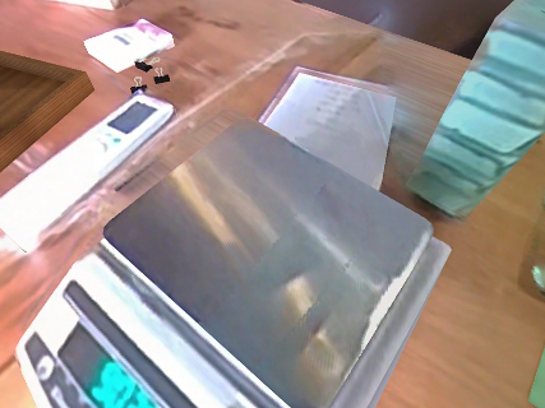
Measure the long white box seen at column 49, row 212 to the small white box seen at column 128, row 50, straight line. Give it in centimetres. Reply in plain English.
Roughly 26.1 cm in a straight line.
Estimate depth: the spot at pixel column 285, row 245. Give it in centimetres. Reply in plain English.
The camera is 20.5 cm from the spot at pixel column 285, row 245.
Which is the more faraway one, the small white box seen at column 128, row 50 or the long white box seen at column 49, row 212? Reply in plain English.
That would be the small white box.
Which is closest to the camera between the digital weighing scale seen at column 304, row 324 and the wooden tray seen at column 56, row 109? Reply in plain English.
The digital weighing scale is nearer.
Depth estimate for the spot at pixel column 156, row 295, please. Give it in centimetres. Reply in plain English.
Looks like 19.3 cm.
Distance from the digital weighing scale seen at column 304, row 324 to the wooden tray seen at column 56, row 109 in centimetres? Reply in plain English.
My estimate is 36.0 cm.
Compute the depth of the spot at pixel column 31, row 205 in camera coordinates. Give it in centimetres. Reply in plain English.
Roughly 27.5 cm from the viewpoint.
